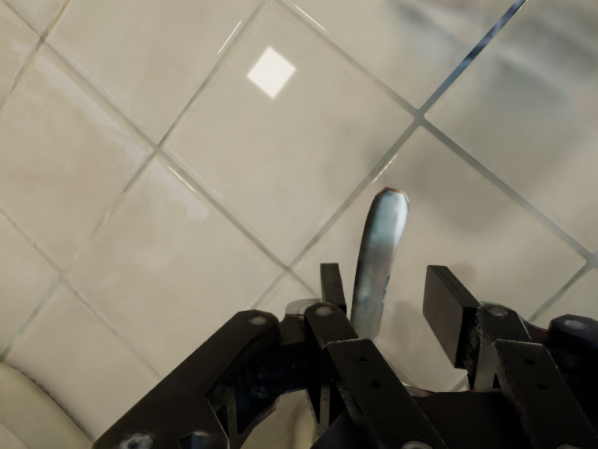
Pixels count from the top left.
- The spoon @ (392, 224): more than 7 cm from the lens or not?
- yes
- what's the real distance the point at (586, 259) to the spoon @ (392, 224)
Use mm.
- My estimate is 134 mm.
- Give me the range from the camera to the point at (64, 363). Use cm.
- About 29.3 cm from the camera.
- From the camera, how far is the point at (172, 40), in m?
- The depth is 0.262 m.
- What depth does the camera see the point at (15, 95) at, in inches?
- Around 11.5 in.
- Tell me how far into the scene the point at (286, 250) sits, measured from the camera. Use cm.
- Looks like 25.2 cm.
